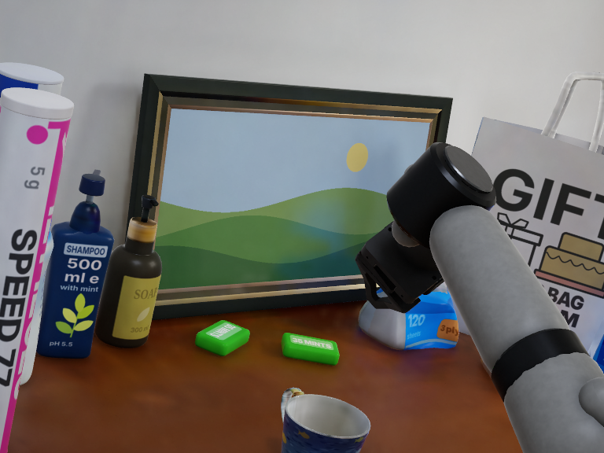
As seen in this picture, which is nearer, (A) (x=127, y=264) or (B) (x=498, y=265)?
(B) (x=498, y=265)

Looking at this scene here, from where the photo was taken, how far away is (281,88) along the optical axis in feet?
5.56

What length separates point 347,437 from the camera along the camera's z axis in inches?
47.39

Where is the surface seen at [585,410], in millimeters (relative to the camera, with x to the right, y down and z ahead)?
(172, 112, 709)

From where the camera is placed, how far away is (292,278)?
5.923 feet

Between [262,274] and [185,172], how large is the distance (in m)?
0.23

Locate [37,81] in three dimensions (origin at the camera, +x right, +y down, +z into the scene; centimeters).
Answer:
(-26.4, -14.4, 116.1)

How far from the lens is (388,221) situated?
1.92m

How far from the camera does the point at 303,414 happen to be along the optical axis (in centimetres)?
128.1

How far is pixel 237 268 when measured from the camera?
1727 millimetres

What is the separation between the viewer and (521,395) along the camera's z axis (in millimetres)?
737

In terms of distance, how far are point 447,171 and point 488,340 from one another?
0.13m

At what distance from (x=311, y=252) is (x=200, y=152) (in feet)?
0.94

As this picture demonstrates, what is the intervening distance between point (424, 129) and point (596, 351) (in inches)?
17.85

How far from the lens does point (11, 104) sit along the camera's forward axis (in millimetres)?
1071

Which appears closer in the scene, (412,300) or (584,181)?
(412,300)

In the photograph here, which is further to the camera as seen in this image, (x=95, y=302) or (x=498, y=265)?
(x=95, y=302)
